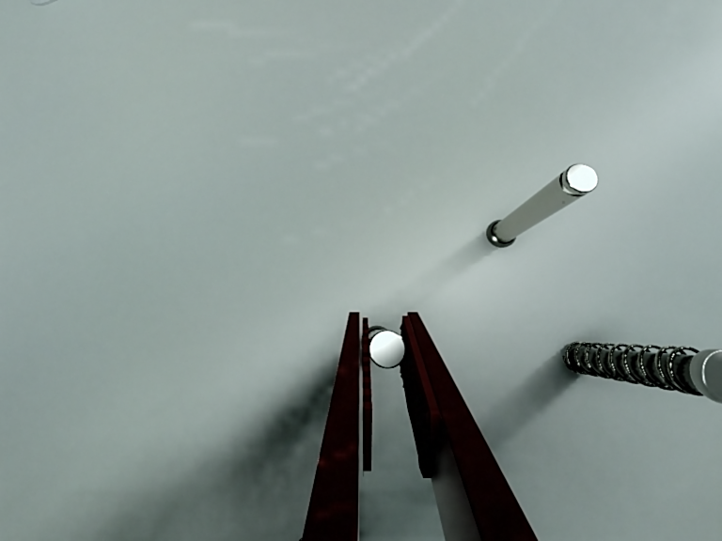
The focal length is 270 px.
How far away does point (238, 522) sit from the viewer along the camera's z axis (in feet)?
0.41

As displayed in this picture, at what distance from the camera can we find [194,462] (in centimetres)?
13.0

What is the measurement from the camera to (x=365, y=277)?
0.496ft

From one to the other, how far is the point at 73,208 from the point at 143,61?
0.357 ft

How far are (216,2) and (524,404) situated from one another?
324mm

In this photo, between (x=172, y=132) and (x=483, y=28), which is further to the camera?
(x=483, y=28)

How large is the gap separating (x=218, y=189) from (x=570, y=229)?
0.683 ft

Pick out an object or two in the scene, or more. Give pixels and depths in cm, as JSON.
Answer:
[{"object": "coil spring", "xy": [642, 370], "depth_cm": 10.2}, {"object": "silver metal pin", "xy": [383, 355], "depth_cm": 8.4}]

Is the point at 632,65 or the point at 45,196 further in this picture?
the point at 632,65

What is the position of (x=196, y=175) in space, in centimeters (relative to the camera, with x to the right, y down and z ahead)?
(-10.0, -5.8, 16.4)

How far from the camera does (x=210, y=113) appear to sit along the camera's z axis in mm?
174

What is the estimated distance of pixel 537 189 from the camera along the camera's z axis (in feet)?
0.54

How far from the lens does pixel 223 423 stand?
13.4 cm

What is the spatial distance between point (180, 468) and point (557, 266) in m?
0.22

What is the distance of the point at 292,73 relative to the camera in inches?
7.14

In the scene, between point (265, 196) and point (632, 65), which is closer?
point (265, 196)

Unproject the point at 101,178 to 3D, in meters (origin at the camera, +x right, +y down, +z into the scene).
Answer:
(-0.156, -0.055, 0.163)

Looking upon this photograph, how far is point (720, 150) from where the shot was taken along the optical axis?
17.1cm
